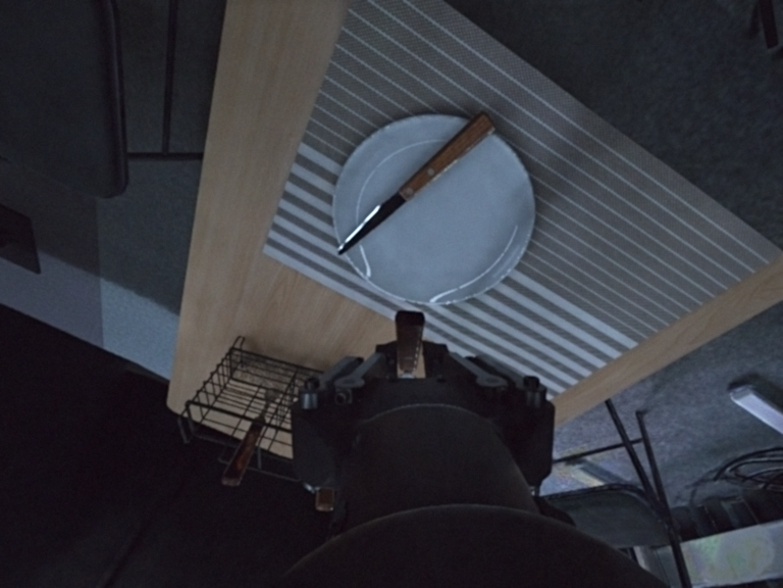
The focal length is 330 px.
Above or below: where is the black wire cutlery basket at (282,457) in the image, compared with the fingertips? Below
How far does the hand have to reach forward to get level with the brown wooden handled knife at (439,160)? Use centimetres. Approximately 7.8 centimetres
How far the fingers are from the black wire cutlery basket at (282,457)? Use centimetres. Approximately 34.3 centimetres
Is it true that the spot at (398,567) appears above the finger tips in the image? No
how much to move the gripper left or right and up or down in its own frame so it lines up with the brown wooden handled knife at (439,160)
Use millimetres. 30 millimetres right, 142 millimetres up
